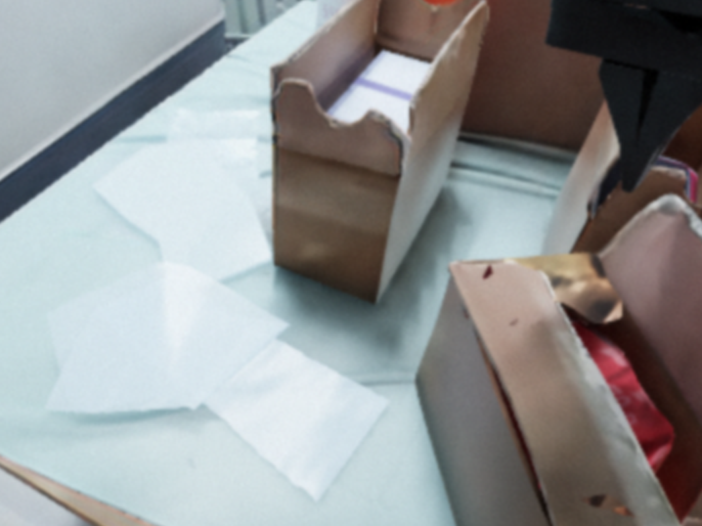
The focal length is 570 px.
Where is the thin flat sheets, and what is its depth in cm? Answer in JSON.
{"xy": [191, 351], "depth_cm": 43.8}
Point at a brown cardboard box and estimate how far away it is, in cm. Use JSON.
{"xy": [361, 164], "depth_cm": 41.9}
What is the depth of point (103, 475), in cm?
40.4
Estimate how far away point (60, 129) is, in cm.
131.3
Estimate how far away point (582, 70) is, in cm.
60.4
